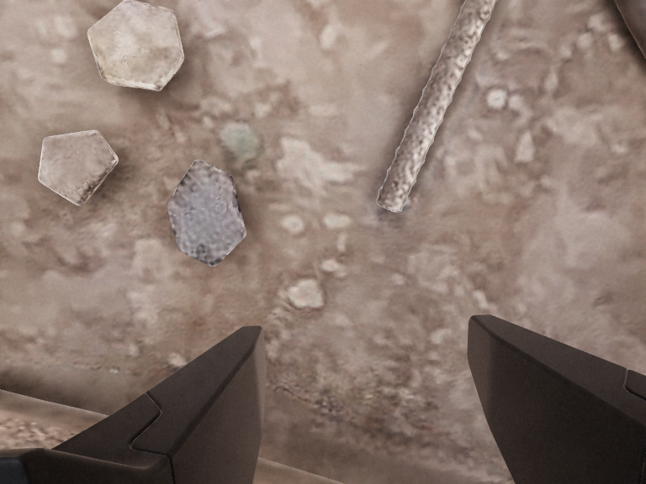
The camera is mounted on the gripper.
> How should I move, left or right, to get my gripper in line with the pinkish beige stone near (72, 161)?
Left.
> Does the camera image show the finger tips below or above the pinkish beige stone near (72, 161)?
In the camera image, the finger tips are below the pinkish beige stone near (72, 161).
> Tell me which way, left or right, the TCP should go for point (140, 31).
I'm going with left.
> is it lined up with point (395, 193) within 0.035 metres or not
yep
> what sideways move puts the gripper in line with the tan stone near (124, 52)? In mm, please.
Looks like 66 millimetres to the left.
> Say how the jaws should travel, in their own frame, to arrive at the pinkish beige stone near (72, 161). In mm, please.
It's 83 millimetres to the left, 27 millimetres up and 68 millimetres forward in the gripper's frame.
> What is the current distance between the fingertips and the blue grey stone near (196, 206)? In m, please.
I'd put it at 0.084 metres.
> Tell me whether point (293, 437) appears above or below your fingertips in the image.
Point (293, 437) appears below the fingertips in the image.
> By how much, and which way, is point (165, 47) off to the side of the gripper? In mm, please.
Best guess: 55 millimetres to the left.
